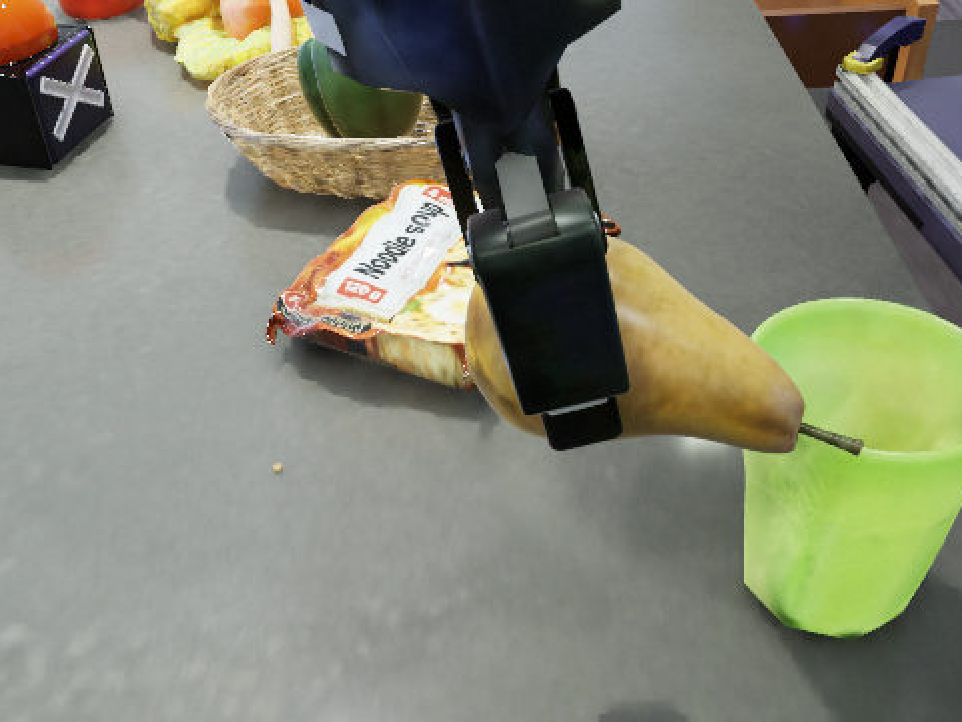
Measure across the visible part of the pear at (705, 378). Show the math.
True size: about 3.9 cm
Edge pixels: (658, 437), (742, 333)
Size in the image = sqrt((742 - 658)^2 + (437 - 333)^2) = 134 px
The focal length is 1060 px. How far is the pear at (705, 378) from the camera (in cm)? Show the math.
Depth = focal length * true size / size in the image = 1060 * 3.9 / 134 = 30.9 cm
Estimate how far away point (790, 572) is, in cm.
39.4
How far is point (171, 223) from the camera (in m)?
0.697
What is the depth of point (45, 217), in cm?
71.5
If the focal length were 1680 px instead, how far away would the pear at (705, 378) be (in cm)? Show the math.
Depth = focal length * true size / size in the image = 1680 * 3.9 / 134 = 48.9 cm
